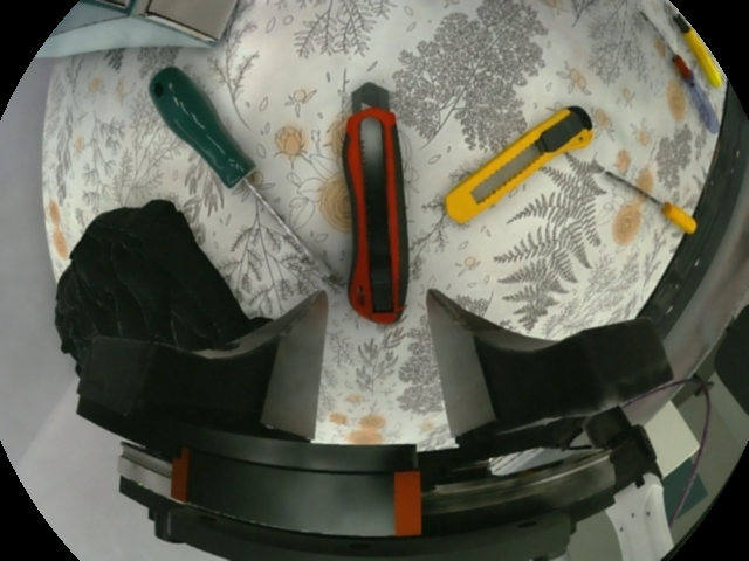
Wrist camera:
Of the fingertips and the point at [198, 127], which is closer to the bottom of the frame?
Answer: The fingertips are nearer the bottom of the frame than the point at [198, 127].
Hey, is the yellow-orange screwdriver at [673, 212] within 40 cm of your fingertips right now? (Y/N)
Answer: Y
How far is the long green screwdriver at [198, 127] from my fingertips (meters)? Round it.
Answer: About 0.14 m from the long green screwdriver at [198, 127].
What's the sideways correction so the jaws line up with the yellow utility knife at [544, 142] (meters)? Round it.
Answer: Should be 0.11 m to the right.
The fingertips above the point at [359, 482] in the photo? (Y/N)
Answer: Y.
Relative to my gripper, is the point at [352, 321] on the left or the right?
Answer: Left, no doubt.
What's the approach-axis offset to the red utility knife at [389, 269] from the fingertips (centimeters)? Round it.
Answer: Around 3 cm to go.
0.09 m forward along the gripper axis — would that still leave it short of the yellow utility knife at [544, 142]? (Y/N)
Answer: N
